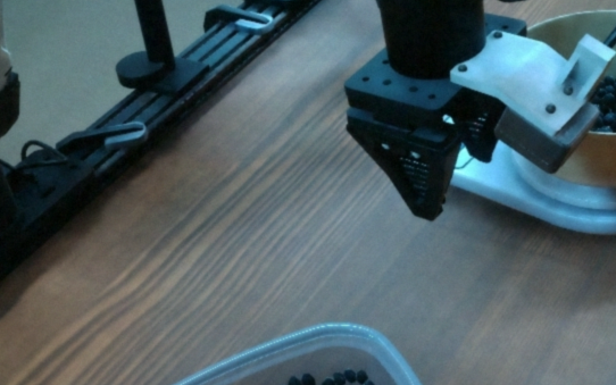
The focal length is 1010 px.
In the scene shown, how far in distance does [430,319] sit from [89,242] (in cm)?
29.4

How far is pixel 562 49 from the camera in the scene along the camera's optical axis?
0.81m

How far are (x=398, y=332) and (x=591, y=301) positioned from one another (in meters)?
0.14

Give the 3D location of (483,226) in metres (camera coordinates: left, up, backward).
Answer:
(-0.136, -0.026, -0.774)

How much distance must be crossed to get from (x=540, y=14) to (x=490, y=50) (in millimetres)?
482

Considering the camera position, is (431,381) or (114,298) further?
(114,298)

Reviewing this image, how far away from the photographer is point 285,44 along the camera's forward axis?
1031mm

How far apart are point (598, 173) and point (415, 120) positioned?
0.21m

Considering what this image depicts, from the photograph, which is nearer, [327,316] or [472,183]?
[327,316]

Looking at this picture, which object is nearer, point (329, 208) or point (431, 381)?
point (431, 381)

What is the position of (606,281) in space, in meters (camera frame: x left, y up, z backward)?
(-0.213, -0.063, -0.712)

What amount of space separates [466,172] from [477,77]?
0.847ft

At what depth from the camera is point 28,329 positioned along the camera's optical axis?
0.75 meters

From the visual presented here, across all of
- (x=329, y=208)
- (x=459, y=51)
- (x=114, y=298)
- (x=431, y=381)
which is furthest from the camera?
(x=329, y=208)

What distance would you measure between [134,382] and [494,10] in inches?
21.89

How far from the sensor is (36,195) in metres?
0.83

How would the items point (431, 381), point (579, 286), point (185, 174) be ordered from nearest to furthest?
point (431, 381)
point (579, 286)
point (185, 174)

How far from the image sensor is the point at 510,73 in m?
0.54

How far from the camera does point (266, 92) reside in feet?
3.17

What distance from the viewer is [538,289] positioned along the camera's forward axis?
71.5cm

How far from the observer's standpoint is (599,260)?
729mm

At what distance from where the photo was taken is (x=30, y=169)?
2.814ft

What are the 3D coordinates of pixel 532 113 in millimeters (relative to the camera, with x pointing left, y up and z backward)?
(-117, 42, -523)
